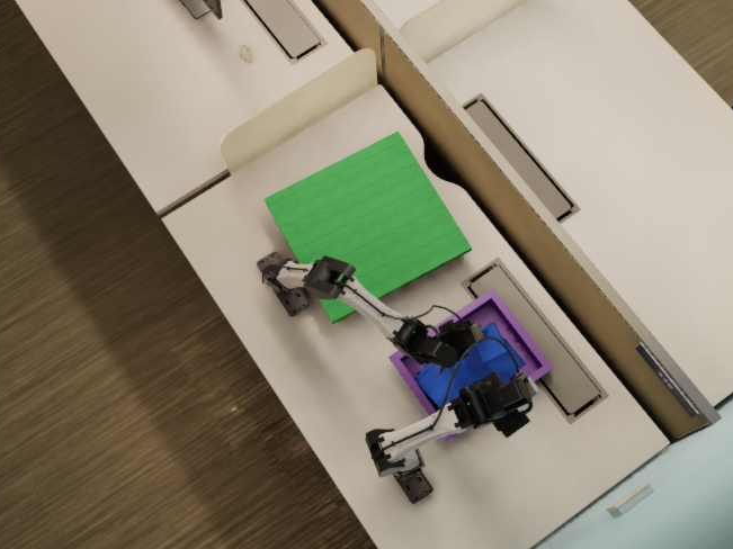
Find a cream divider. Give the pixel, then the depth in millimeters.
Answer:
(233, 147), 2464 millimeters

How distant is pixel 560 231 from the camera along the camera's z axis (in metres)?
2.174

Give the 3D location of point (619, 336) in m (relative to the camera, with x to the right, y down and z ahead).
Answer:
(0.665, 0.164, 2.186)

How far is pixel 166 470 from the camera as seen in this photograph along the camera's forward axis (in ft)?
10.251

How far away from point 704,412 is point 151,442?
79.53 inches

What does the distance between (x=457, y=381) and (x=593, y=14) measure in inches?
53.06

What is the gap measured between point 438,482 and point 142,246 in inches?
69.33

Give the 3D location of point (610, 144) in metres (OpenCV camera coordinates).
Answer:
(0.761, -0.405, 2.600)

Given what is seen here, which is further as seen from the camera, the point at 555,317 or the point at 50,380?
the point at 50,380

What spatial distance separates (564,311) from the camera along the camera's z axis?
8.021 ft

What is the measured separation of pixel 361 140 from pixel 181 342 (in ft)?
3.959

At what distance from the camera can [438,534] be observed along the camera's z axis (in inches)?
86.14

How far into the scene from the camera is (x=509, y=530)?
2182 millimetres

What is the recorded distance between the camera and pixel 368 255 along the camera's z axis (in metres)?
2.350

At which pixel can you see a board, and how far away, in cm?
(345, 204), 240.6 cm

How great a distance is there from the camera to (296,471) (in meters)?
3.098

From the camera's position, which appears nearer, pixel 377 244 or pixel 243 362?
pixel 377 244

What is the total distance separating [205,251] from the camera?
8.167ft

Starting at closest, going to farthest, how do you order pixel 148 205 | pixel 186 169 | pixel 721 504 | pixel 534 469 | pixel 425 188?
pixel 721 504, pixel 534 469, pixel 425 188, pixel 186 169, pixel 148 205
